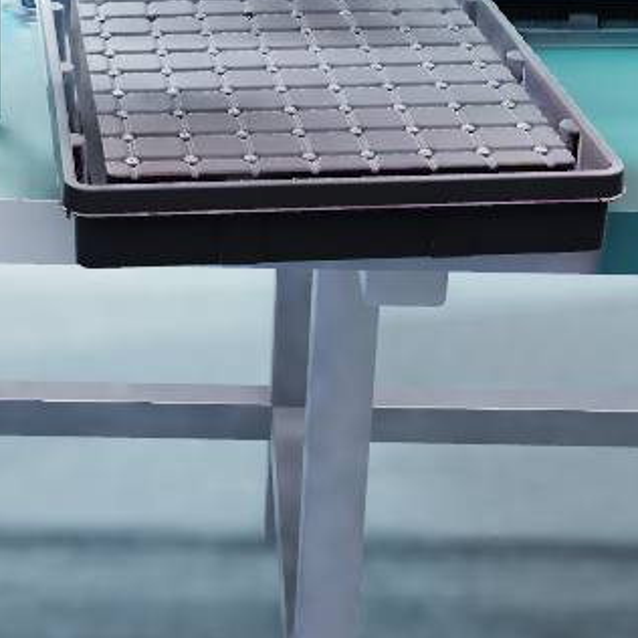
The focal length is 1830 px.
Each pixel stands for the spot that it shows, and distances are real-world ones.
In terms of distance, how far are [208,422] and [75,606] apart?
8.13 inches

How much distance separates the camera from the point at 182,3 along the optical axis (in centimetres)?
88.8

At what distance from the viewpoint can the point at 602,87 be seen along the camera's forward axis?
2.983 feet

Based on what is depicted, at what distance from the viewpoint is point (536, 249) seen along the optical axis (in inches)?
29.01

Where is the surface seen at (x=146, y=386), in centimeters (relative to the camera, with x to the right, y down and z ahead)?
(-16.2, 6.3, 171.3)

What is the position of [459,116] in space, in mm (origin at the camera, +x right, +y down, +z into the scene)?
(59, -86, 775)

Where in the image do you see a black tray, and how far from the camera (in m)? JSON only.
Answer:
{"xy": [168, 221], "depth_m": 0.703}

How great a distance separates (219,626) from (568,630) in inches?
12.27

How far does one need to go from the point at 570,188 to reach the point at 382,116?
0.091 meters

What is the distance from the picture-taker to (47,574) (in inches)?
66.82

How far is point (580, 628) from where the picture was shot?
5.495ft

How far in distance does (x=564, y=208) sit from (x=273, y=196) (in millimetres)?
118

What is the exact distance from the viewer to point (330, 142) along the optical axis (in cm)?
74.0

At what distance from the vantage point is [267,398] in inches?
67.13

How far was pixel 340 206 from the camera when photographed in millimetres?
707
